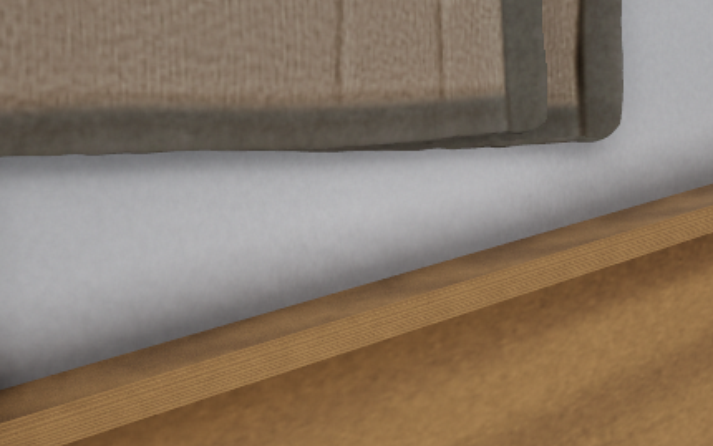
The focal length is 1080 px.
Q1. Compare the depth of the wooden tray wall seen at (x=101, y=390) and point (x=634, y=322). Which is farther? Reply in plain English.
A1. It's point (x=634, y=322).

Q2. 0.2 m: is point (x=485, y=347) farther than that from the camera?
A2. yes

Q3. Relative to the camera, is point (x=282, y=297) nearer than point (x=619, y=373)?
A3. yes

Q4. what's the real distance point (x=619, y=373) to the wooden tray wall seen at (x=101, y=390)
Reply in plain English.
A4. Close to 0.172 m.

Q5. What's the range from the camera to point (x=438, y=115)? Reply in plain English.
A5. 0.289 m.

